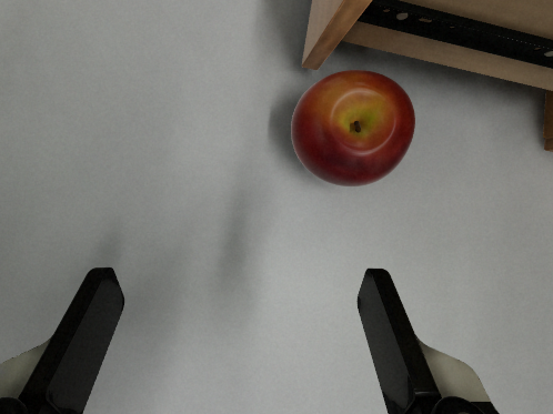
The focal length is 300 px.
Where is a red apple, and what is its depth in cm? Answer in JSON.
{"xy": [332, 141], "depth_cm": 18.2}
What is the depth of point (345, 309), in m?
0.243
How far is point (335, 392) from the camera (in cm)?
23.6
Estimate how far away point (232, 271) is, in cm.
23.6
